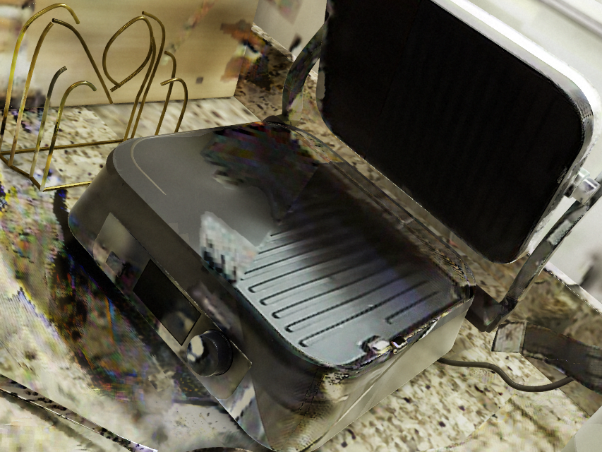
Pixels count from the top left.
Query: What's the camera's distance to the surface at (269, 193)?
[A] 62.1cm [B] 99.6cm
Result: A
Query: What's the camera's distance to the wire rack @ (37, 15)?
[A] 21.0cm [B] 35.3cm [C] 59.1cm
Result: C
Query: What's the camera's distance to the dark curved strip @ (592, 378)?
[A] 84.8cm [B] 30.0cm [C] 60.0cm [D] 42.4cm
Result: C
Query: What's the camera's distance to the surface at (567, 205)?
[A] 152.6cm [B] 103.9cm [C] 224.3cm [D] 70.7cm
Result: D
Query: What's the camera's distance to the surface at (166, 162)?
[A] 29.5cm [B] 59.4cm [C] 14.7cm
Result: B
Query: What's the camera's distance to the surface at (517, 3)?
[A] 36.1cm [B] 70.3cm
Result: B
